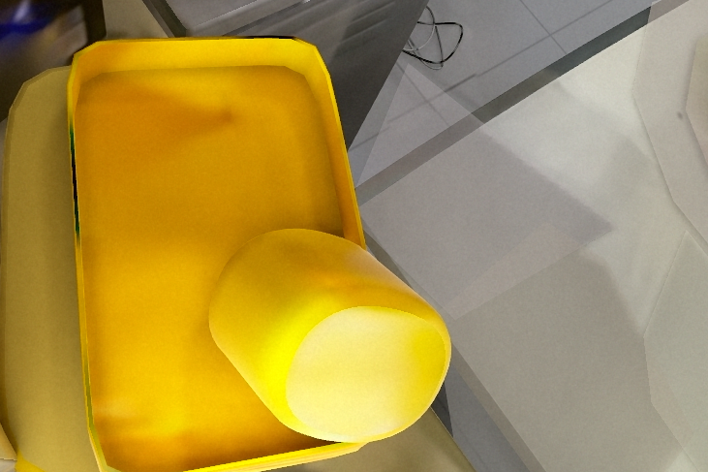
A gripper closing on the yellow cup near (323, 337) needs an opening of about 9 cm.
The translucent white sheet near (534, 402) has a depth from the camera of 43 cm.
